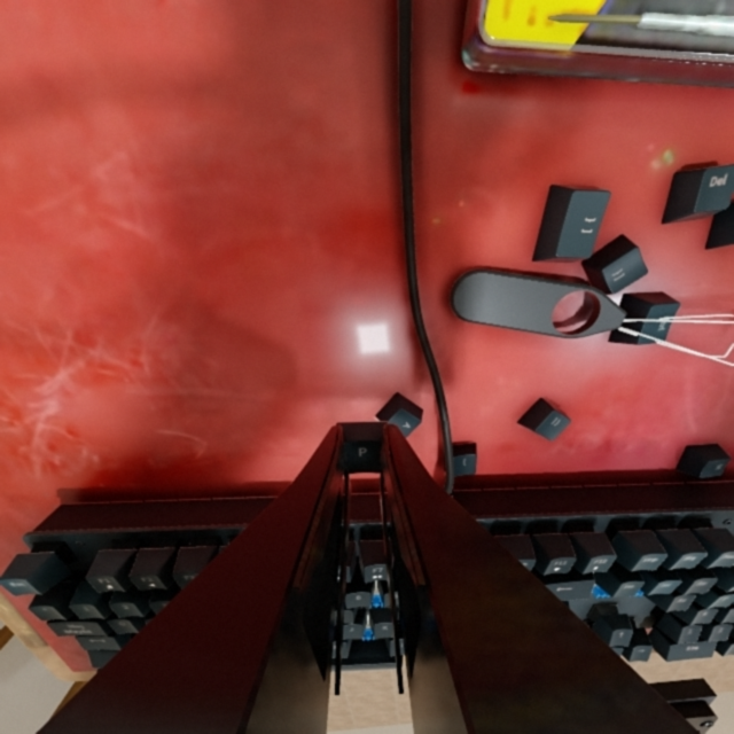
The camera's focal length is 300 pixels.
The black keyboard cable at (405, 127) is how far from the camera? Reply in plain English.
It's 100 mm away.
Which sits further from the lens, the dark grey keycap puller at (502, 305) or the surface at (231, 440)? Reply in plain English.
The surface at (231, 440), by depth.
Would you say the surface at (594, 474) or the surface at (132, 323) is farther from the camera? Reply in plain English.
The surface at (594, 474) sits farther back.
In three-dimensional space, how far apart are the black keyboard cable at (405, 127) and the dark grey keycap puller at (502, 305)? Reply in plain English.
Around 75 mm, point to point.
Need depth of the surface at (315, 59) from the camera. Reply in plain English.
Roughly 97 mm from the viewpoint.
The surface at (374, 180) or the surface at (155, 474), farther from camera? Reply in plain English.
The surface at (155, 474) is farther.
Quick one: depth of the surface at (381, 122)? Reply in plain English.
Around 104 mm.
